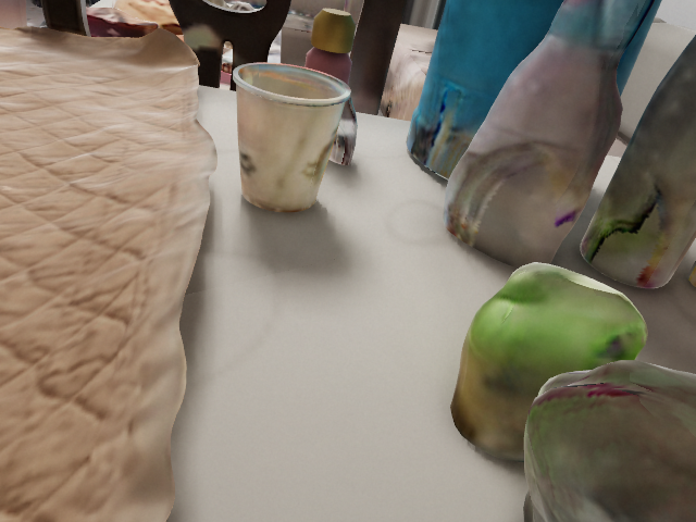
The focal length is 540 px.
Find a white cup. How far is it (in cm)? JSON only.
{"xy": [278, 108], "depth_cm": 31.5}
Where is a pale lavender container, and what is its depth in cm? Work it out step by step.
Location: (499, 201)
Endpoints: (502, 87), (608, 150)
Apparent size = sqrt((608 - 502)^2 + (150 - 87)^2) = 123 px
True size ≈ 7.5 cm
Distance = focal length * true size / apparent size = 540 * 7.5 / 123 = 32.9 cm
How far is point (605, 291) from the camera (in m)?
0.211
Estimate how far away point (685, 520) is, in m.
0.129
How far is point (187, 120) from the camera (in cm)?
40.6
